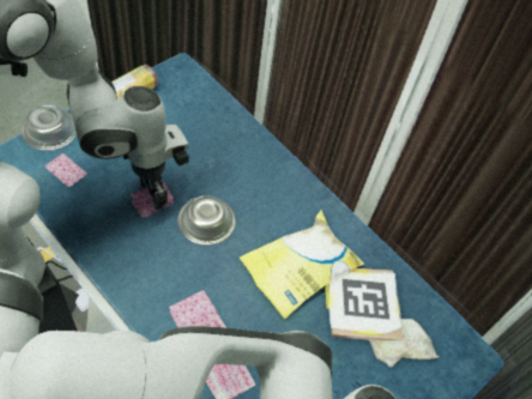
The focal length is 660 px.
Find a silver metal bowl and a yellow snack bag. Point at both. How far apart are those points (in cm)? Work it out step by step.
Silver metal bowl: at (48, 124), depth ≈ 159.8 cm
Yellow snack bag: at (284, 285), depth ≈ 148.2 cm
Difference across the image ≈ 69.4 cm
Depth difference = 159.8 - 148.2 = 11.6 cm
Straight-line distance = sqrt(difference across the image^2 + depth difference^2) = sqrt(69.4^2 + 11.6^2) = 70.4 cm
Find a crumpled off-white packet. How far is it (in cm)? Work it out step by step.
Pixel: (412, 330)
Opposite edges: (377, 359), (427, 334)
Span in pixels = sqrt((427 - 377)^2 + (359 - 334)^2) = 56 px
Physical span ≈ 13.0 cm
Depth = focal length * physical span / span in pixels = 660 * 13.0 / 56 = 153.2 cm
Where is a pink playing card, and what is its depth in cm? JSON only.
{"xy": [66, 165], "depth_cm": 159.2}
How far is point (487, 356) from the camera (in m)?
1.488
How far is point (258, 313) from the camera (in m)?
1.466
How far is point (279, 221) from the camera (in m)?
1.596
